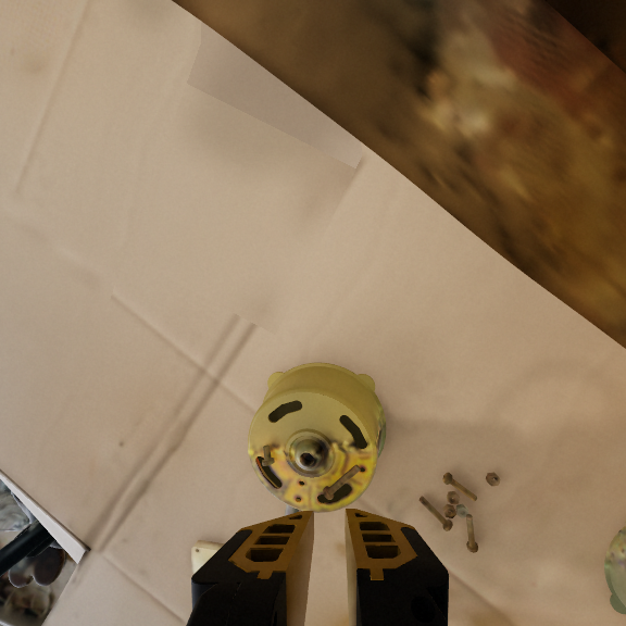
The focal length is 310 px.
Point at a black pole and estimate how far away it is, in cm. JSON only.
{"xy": [11, 553], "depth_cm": 58.4}
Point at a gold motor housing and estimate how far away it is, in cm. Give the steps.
Location: (310, 420)
Opposite edges: (248, 439), (385, 439)
Size in the image = 385 - 248 = 137 px
Actual size ≈ 8.1 cm
Distance = focal length * actual size / size in the image = 310 * 8.1 / 137 = 18.3 cm
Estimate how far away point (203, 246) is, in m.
0.197
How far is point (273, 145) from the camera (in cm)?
18.2
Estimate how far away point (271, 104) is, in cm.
17.9
